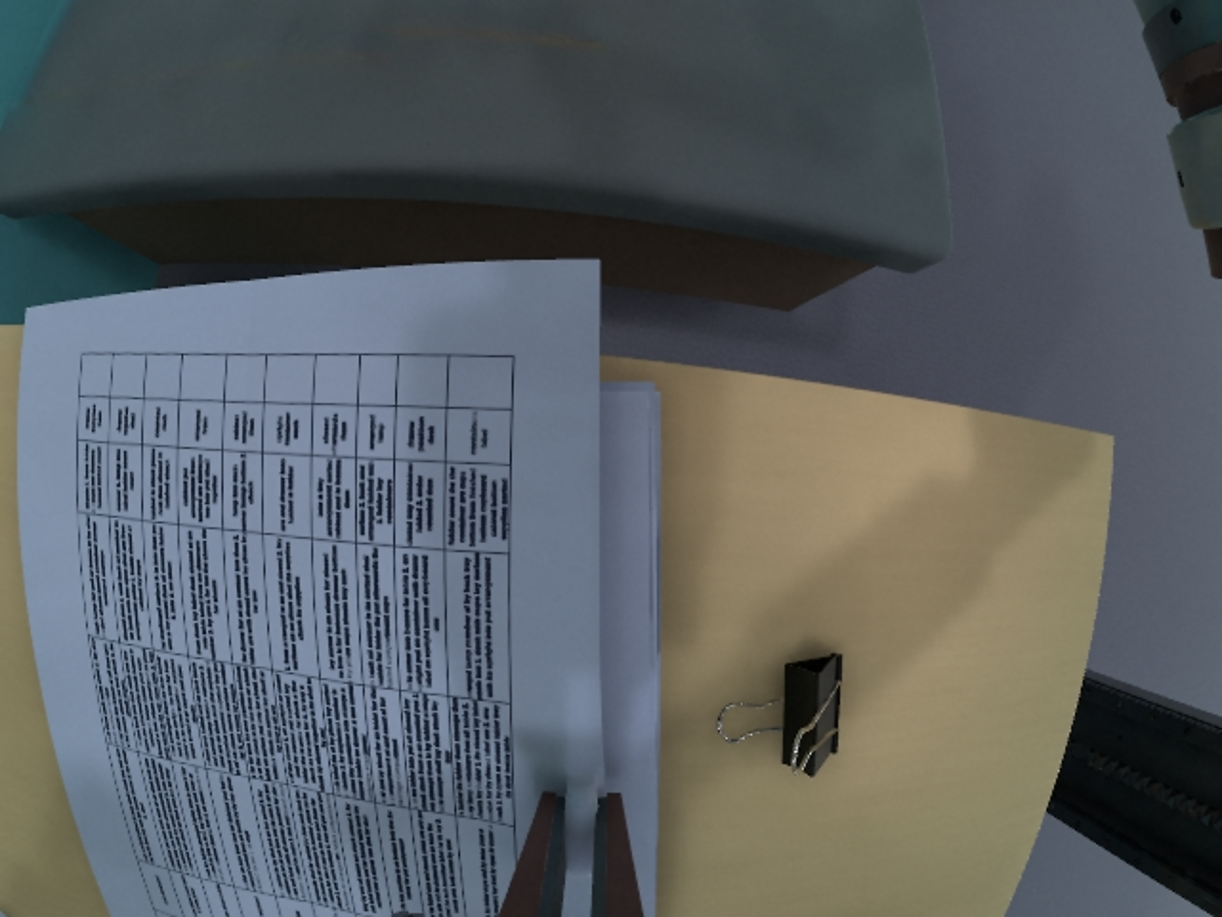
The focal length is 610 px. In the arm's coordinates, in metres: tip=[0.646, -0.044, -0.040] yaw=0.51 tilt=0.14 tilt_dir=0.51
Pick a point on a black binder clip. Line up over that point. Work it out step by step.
Black binder clip: pixel (814, 738)
Spot straight below the gripper: (574, 784)
Error right in the image ≈ 0.082 m
Error up in the image ≈ 0.010 m
Image right, in the arm's axes = (cos(yaw), sin(yaw)) = (cos(0.51), sin(0.51)) = (0.873, 0.488)
Image up, in the arm's axes = (-sin(yaw), cos(yaw)) = (-0.488, 0.873)
Move = error right × image right + error up × image up = 0.082 × (0.873, 0.488) + 0.010 × (-0.488, 0.873) = (0.067, 0.049) m
Target = tip + move = (0.646, -0.044) + (0.067, 0.049) = (0.713, 0.005) m
Length of the move = √(0.067² + 0.049²) = 0.083 m
Lined up to begin with (within 0.02 m)? 0.083 ≥ 0.02, so no
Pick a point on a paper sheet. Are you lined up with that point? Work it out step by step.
Paper sheet: pixel (652, 723)
Spot straight below the gripper: (574, 784)
Error right in the image ≈ 0.026 m
Error up in the image ≈ 0.020 m
Image right, in the arm's axes = (cos(yaw), sin(yaw)) = (cos(0.51), sin(0.51)) = (0.873, 0.488)
Image up, in the arm's axes = (-sin(yaw), cos(yaw)) = (-0.488, 0.873)
Move = error right × image right + error up × image up = 0.026 × (0.873, 0.488) + 0.020 × (-0.488, 0.873) = (0.013, 0.030) m
Target = tip + move = (0.646, -0.044) + (0.013, 0.030) = (0.659, -0.014) m
Length of the move = √(0.013² + 0.030²) = 0.033 m
Lined up (within 0.02 m)? 0.033 ≥ 0.02, so no
